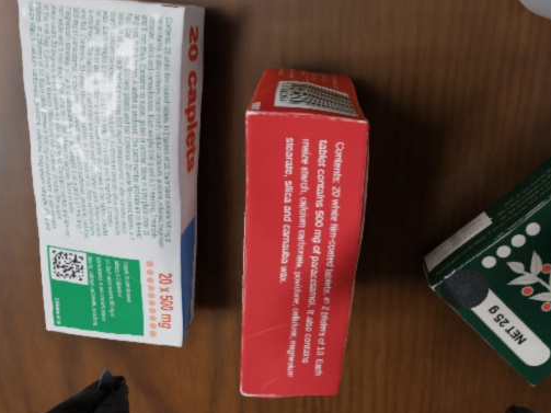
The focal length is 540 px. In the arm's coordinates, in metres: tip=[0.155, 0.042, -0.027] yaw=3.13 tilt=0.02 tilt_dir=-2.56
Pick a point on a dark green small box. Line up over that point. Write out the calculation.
Dark green small box: pixel (521, 248)
Going straight down, the gripper lands at: (319, 275)
Offset right in the image ≈ 0.069 m
Offset up in the image ≈ -0.006 m (measured in the arm's xy plane; from this camera angle, the point appears above the landing spot)
Image right, in the arm's axes = (cos(yaw), sin(yaw)) = (cos(3.13), sin(3.13)) = (-1.000, 0.012)
Image up, in the arm's axes = (-sin(yaw), cos(yaw)) = (-0.012, -1.000)
Move = offset right * image right + offset up * image up = 0.069 * (-1.000, 0.012) + (-0.006) * (-0.012, -1.000) = (-0.069, 0.007) m
Target = tip + move = (0.155, 0.042) + (-0.069, 0.007) = (0.086, 0.049) m
Length of the move = sqrt((-0.069)^2 + 0.007^2) = 0.069 m
Lined up already (within 0.02 m)? 0.069 >= 0.02, so no
